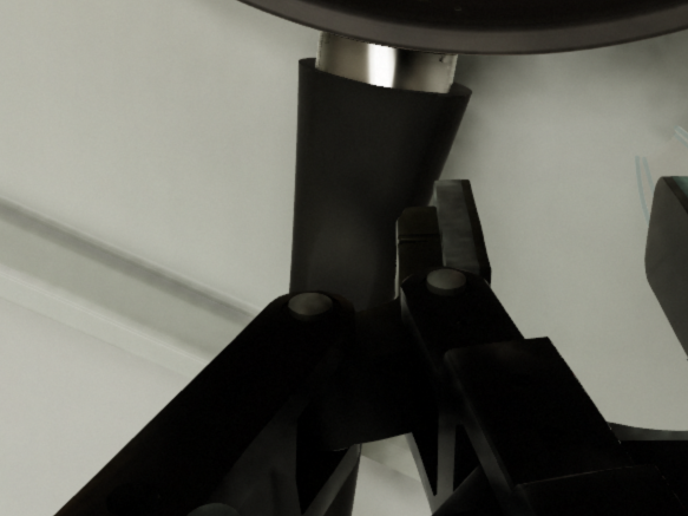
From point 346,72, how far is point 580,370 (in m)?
0.14

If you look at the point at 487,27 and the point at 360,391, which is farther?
the point at 487,27

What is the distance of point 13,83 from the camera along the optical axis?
0.994ft

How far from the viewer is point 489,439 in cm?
8.7

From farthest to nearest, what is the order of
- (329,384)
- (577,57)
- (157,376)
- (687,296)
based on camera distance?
(157,376), (577,57), (687,296), (329,384)

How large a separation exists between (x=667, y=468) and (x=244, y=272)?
23.6cm

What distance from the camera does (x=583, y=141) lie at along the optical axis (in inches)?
10.82

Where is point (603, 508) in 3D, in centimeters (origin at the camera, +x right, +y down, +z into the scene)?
(2.2, 2.1, 7.4)

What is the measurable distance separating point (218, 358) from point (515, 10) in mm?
142

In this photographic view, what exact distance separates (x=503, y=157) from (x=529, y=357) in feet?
0.62

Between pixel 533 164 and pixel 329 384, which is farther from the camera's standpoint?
pixel 533 164

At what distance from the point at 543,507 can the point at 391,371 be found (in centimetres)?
4.6

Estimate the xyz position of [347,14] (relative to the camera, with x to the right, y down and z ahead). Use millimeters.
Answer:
(1, -58, 214)

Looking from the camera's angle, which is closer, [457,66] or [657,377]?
[457,66]

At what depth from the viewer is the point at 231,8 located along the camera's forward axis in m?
0.28

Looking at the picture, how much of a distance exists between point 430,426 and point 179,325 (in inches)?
7.56

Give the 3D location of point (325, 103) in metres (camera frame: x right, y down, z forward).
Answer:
(-0.005, -0.039, 0.230)

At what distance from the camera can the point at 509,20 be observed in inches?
8.36

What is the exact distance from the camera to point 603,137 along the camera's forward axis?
0.27 meters

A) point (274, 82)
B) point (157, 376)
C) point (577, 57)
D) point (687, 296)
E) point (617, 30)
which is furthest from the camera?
point (157, 376)

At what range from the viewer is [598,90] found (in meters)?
0.27

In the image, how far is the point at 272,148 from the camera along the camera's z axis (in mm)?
295

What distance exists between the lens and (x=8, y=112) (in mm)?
308
